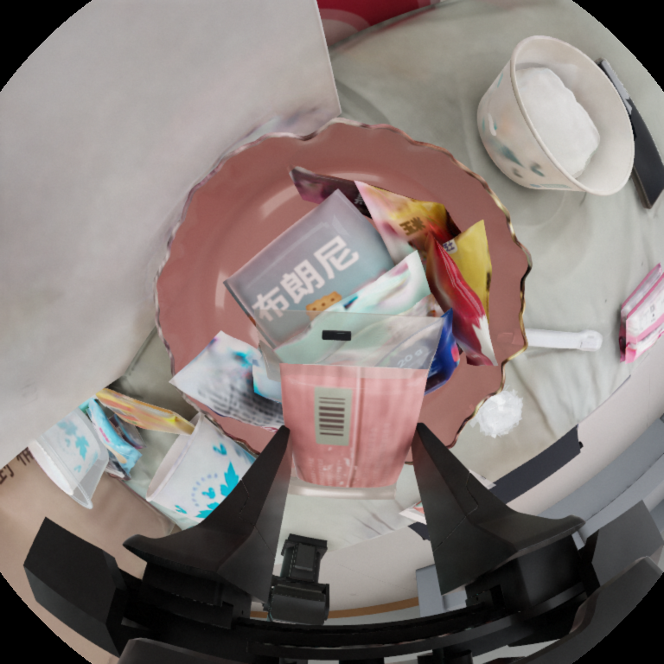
**Question:** Estimate the camera's range to point (322, 388). [cm]
**Answer:** 9.8

**Question:** Does the pink snack pack at (347, 359) appear closer to the camera than the red snack pack at (462, 296) in this picture?
**Answer:** yes

**Question:** I want to know how far point (627, 394) is from the camera. [cm]
**Answer:** 78.0

**Question:** Depth to point (274, 407), please. [cm]
**Answer:** 17.3

**Question:** What's the range from the camera to the grey snack pack at (290, 275) in cm?
**Answer:** 15.9

**Question:** point (571, 254) or point (56, 234) nearer to camera
**Answer:** point (56, 234)

**Question:** Seen from the camera, which is farther off, point (531, 231) or point (212, 431)?
**Answer:** point (212, 431)

